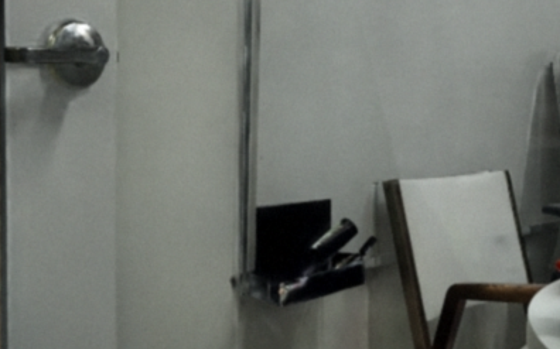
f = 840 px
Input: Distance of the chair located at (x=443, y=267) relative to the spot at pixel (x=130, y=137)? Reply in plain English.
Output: 82 cm
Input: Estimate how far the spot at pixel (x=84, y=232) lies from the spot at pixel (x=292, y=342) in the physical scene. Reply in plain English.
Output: Close to 66 cm.
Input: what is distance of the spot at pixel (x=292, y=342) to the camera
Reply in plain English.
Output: About 168 cm.
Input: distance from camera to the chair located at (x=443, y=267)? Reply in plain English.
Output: Roughly 185 cm from the viewpoint.
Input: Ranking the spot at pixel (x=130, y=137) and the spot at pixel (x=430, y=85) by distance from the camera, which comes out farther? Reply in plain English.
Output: The spot at pixel (x=430, y=85), it's more distant.
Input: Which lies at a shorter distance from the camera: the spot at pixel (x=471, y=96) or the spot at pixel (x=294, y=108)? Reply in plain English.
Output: The spot at pixel (x=294, y=108) is nearer the lens.
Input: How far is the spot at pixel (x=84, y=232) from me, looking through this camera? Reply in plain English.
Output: It's about 115 cm away.
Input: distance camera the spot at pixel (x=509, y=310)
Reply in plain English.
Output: 231 cm from the camera.
